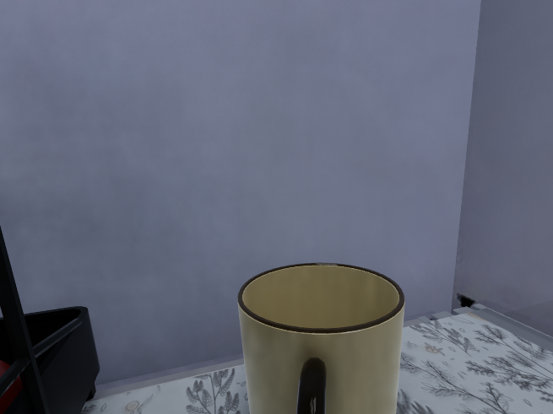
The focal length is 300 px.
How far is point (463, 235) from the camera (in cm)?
36.0
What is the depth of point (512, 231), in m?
0.303
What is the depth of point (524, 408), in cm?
18.4
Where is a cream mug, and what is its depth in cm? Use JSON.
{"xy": [300, 366], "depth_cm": 11.7}
